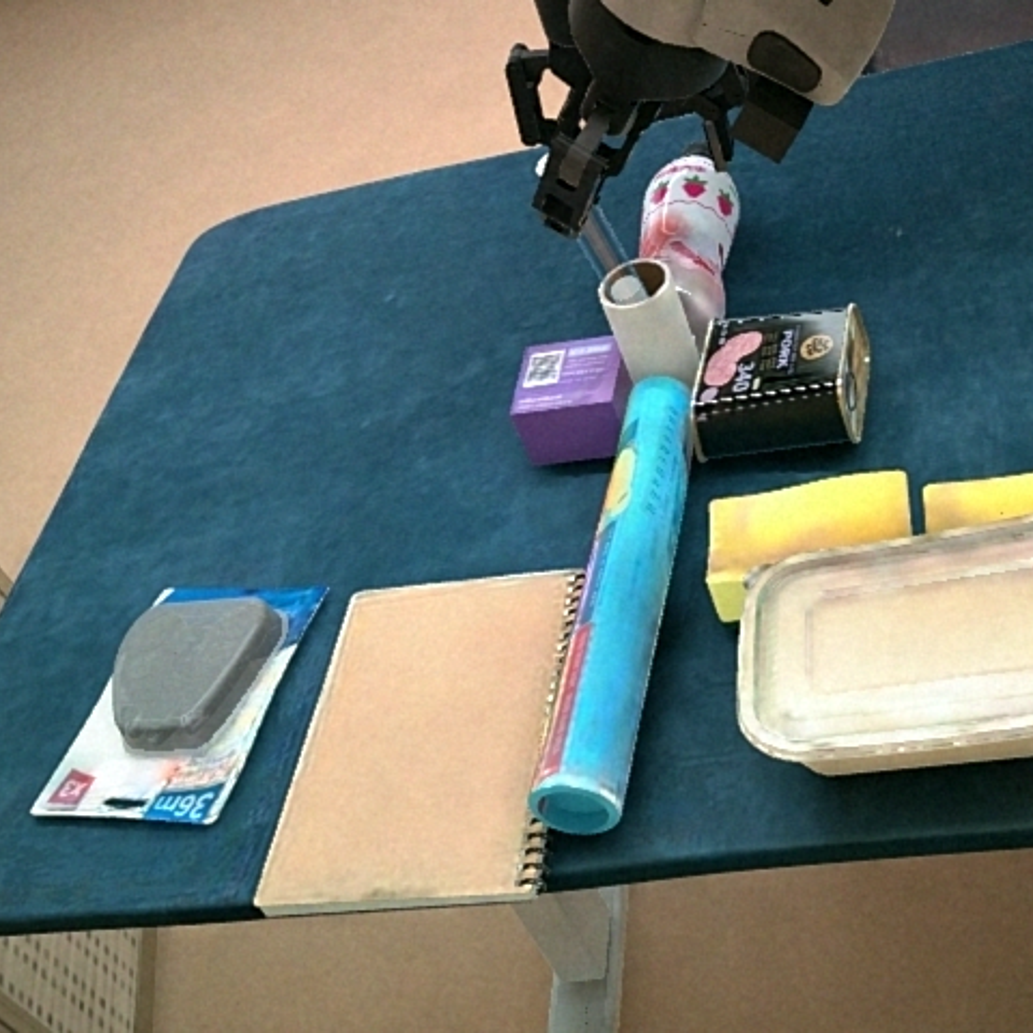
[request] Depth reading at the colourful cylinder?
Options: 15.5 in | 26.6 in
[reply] 26.6 in
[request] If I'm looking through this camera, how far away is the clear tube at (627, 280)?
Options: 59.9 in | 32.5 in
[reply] 32.5 in
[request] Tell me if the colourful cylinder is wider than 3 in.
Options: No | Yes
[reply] No
